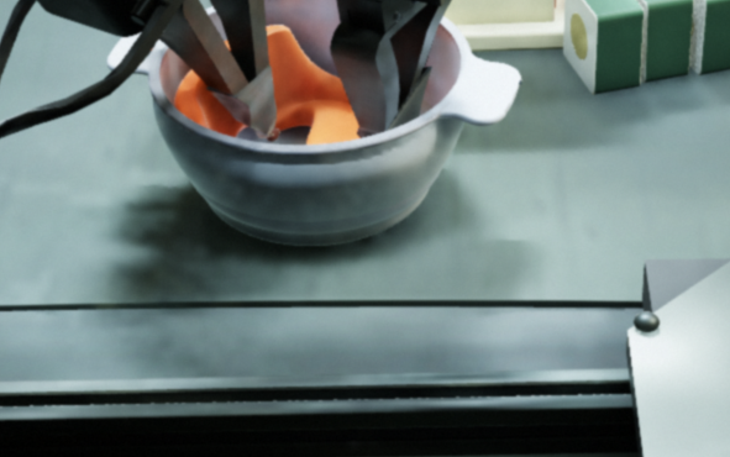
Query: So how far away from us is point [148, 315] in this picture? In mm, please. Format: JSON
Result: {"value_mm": 696}
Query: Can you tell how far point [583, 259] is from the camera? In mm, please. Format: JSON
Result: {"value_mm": 711}
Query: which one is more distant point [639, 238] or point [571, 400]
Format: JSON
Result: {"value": "point [639, 238]"}
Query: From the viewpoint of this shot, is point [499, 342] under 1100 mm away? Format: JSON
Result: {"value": true}
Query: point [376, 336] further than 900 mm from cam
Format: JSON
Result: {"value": false}
